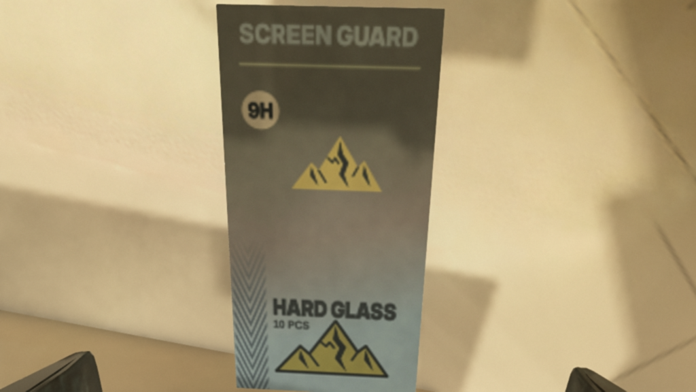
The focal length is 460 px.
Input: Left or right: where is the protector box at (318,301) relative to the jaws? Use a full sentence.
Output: For alignment with the protector box at (318,301), the direction of travel is left.
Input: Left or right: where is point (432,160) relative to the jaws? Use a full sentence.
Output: For alignment with point (432,160), the direction of travel is right.
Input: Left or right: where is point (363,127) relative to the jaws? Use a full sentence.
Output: For alignment with point (363,127), the direction of travel is right.
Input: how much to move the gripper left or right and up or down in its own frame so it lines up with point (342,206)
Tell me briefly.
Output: Move the gripper 1 millimeter right and 13 millimeters down.
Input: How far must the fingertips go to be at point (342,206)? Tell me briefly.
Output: The separation between the fingertips and point (342,206) measures 119 millimeters.
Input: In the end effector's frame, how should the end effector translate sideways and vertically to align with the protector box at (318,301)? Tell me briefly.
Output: Go 11 millimeters left and 61 millimeters down.
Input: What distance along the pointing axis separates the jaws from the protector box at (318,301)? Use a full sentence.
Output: The forward distance from the fingertips along the gripper's axis to the protector box at (318,301) is 114 millimeters.
